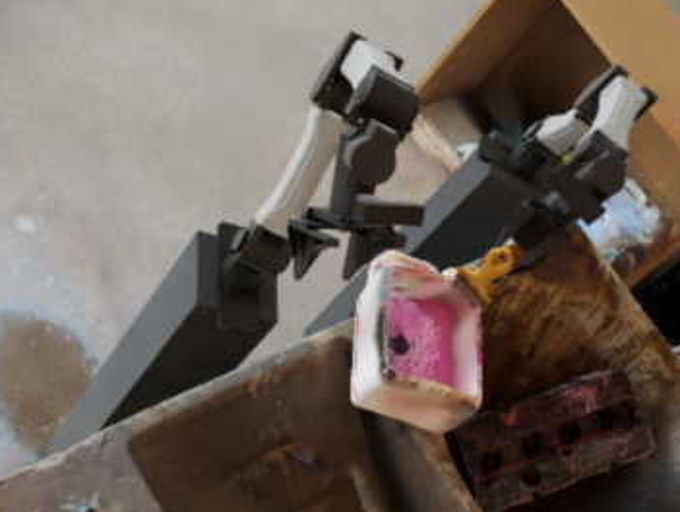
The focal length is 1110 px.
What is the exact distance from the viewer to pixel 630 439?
2099 millimetres

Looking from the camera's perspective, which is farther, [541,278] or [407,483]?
[541,278]

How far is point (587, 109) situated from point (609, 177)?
342 mm

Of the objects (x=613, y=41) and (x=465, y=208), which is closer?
(x=465, y=208)

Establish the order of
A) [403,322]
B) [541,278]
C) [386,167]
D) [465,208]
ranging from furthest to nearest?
[465,208] > [541,278] > [403,322] > [386,167]

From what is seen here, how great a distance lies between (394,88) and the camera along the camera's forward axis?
4.559ft

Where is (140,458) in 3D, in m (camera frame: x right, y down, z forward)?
(-0.280, 0.284, 1.544)

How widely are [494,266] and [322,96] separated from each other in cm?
35.6

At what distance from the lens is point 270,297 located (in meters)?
1.78

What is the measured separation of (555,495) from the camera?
7.219ft

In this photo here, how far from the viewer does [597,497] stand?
2.18 meters

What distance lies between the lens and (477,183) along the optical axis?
2.27m

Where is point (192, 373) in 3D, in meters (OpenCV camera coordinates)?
(-0.251, 0.200, 1.880)

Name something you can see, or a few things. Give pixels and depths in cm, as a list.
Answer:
- yellow handled paintbrush [463,284]: 173.6 cm
- engine valve cover [508,489]: 200.7 cm

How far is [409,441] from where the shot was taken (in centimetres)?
177.3

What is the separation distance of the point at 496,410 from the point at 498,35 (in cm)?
170.8

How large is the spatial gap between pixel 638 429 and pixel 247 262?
0.89m

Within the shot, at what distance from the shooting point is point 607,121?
1764 mm
